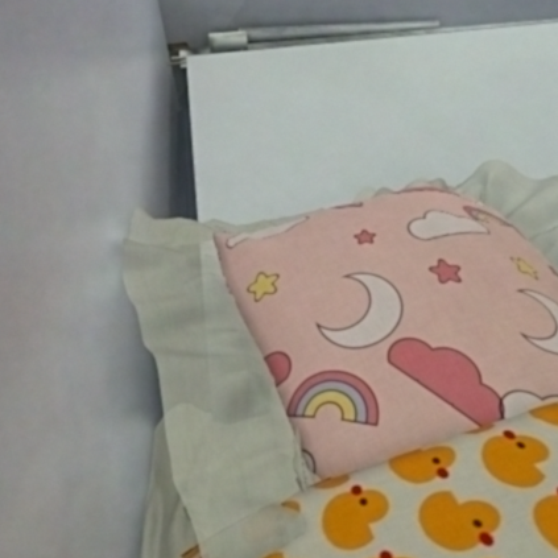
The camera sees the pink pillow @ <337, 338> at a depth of 18.5 cm.
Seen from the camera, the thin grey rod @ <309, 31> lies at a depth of 46.9 cm.
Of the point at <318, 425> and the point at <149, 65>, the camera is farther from the point at <149, 65>.
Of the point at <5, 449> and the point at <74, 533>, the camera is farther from the point at <74, 533>.
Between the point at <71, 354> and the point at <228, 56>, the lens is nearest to the point at <71, 354>.
